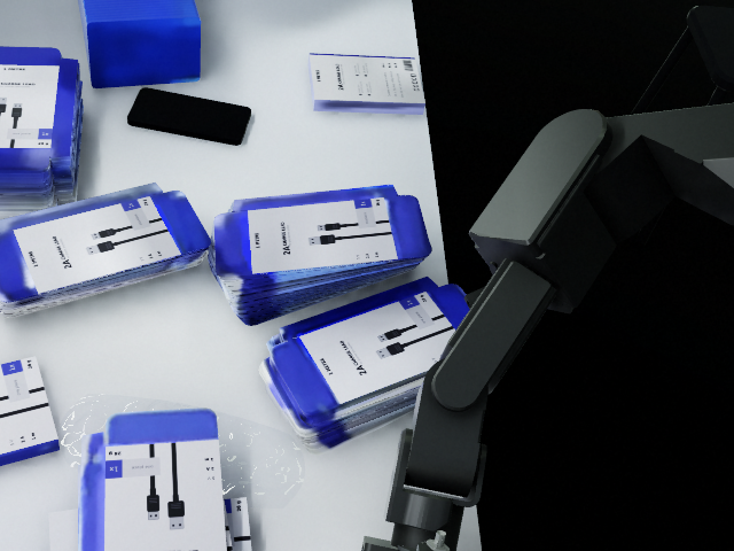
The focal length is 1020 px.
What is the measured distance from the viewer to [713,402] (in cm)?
207.7

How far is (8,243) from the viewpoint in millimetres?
1075

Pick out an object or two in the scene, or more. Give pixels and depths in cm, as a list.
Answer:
- white box (13,416): 96.7 cm

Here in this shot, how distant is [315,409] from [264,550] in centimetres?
14.3

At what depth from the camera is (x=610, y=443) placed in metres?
1.974

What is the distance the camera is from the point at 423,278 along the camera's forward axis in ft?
3.706

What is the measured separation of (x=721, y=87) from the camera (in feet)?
6.816

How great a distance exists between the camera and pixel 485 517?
1.829 m

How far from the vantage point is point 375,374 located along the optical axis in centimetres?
102.6

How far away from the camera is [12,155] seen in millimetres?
1119

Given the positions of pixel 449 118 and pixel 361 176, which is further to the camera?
pixel 449 118

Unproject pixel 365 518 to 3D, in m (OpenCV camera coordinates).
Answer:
(-0.002, 0.230, 0.966)

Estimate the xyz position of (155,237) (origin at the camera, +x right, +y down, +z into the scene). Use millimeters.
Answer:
(-228, -41, 1100)

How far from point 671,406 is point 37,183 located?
1401 mm

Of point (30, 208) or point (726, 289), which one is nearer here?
point (30, 208)

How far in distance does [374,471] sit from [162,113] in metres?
0.569

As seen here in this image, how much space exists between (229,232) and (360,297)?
16.8 centimetres

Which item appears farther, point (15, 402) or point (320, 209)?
point (320, 209)
